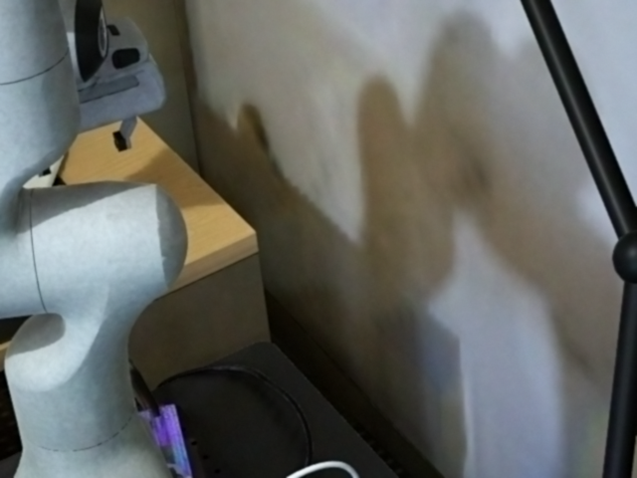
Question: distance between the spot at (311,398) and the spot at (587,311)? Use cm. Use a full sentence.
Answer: Taking depth into account, the spot at (311,398) and the spot at (587,311) are 44 cm apart.

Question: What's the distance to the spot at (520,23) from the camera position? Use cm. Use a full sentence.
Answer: The spot at (520,23) has a depth from the camera of 258 cm.

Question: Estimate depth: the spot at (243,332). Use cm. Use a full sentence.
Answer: The camera depth at the spot at (243,332) is 269 cm.

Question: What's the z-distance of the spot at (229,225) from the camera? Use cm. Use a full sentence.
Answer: The estimated depth of the spot at (229,225) from the camera is 263 cm.

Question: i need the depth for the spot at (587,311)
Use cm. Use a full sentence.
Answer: The z-distance from the camera to the spot at (587,311) is 271 cm.

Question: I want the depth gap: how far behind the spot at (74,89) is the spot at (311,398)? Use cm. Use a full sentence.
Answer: With the spot at (74,89) set to zero depth, the spot at (311,398) sits at 49 cm.

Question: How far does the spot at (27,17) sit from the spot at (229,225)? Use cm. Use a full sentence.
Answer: The Euclidean distance from the spot at (229,225) to the spot at (27,17) measures 79 cm.

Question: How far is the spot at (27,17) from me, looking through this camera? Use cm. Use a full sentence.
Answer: The camera depth at the spot at (27,17) is 187 cm.

